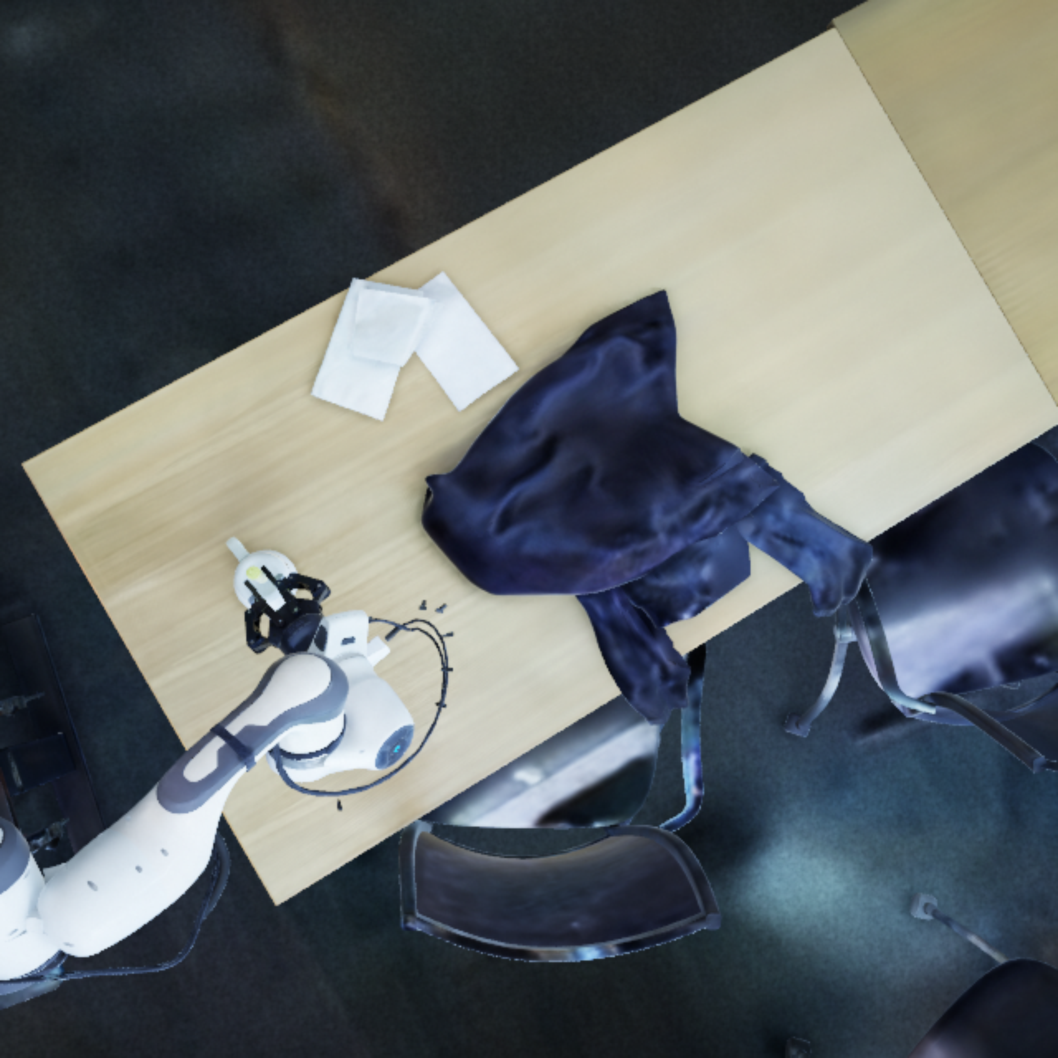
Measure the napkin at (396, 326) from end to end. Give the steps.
Physical size ≈ 10.6 cm
Opposite edges: (391, 363), (402, 294)
Size in the image = √((402 - 391)² + (363 - 294)²) = 70 px
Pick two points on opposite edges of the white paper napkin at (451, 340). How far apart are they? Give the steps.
Physical size ≈ 11.3 cm
Opposite edges: (423, 362), (480, 320)
Size in the image = √((480 - 423)² + (362 - 320)²) = 71 px
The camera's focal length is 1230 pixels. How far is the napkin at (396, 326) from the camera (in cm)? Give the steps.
Depth = focal length × physical size / size in the image = 1230 × 10.6 / 70 = 186.3 cm
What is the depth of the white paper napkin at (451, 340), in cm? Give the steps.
Depth = focal length × physical size / size in the image = 1230 × 11.3 / 71 = 195.8 cm
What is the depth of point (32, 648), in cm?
244.2
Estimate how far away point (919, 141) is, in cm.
207.2
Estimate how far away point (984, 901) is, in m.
2.709
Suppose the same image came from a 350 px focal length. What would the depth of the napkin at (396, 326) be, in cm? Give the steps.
Depth = focal length × physical size / size in the image = 350 × 10.6 / 70 = 53.0 cm
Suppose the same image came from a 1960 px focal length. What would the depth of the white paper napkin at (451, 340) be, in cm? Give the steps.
Depth = focal length × physical size / size in the image = 1960 × 11.3 / 71 = 311.9 cm
